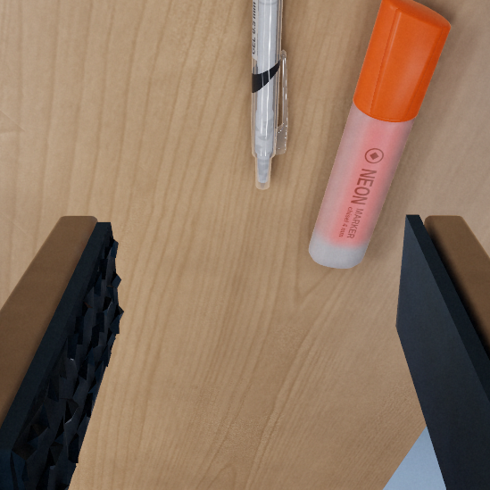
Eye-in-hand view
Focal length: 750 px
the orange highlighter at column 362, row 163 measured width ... 24 millimetres
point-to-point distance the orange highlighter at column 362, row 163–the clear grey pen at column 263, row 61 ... 55 millimetres
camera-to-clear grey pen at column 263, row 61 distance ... 260 millimetres
